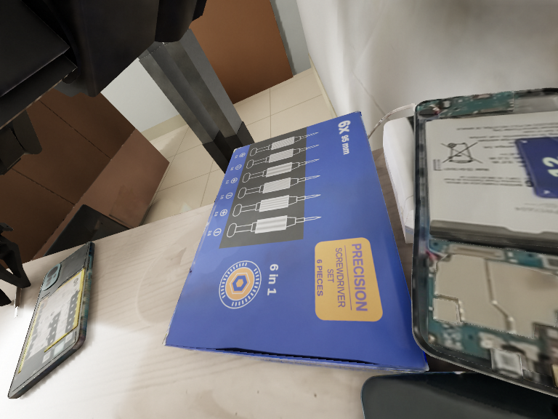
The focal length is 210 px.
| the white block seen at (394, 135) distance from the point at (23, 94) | 0.204m. |
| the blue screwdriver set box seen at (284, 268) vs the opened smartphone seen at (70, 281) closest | The blue screwdriver set box. |
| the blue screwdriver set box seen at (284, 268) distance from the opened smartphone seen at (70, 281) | 0.297m. |
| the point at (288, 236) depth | 0.155m. |
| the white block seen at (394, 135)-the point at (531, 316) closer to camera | The point at (531, 316). |
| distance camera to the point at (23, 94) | 0.093m. |
